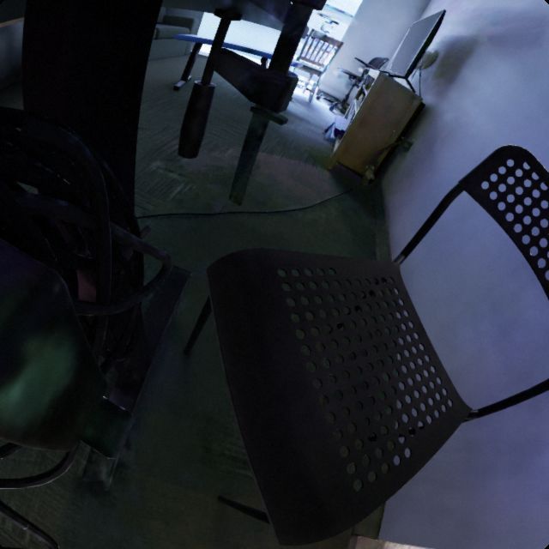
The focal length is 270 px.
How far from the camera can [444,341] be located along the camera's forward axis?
24.03 inches

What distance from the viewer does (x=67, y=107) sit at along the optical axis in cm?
8.3

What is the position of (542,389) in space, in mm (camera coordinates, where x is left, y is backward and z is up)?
(-397, -220, -171)

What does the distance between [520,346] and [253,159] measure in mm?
607

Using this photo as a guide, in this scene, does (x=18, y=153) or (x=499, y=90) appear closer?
(x=18, y=153)

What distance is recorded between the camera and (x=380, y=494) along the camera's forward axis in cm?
21.0

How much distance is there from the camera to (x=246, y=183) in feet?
0.921

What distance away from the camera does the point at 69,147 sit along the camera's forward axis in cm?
4.3

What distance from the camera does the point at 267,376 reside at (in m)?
0.289

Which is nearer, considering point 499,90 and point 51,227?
point 51,227

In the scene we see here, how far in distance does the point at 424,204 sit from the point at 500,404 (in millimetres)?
904

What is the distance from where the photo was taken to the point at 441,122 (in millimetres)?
1009

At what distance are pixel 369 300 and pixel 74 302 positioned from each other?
15.64 inches

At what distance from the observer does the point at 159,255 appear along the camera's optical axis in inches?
4.69

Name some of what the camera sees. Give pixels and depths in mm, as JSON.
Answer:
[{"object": "screen", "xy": [410, 53], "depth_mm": 1164}, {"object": "black chair", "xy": [286, 441], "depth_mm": 246}]

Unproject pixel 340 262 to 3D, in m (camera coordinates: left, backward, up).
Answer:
(-0.106, -0.421, 0.019)

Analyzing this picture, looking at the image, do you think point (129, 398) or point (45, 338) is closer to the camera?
point (45, 338)

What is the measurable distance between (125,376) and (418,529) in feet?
2.411
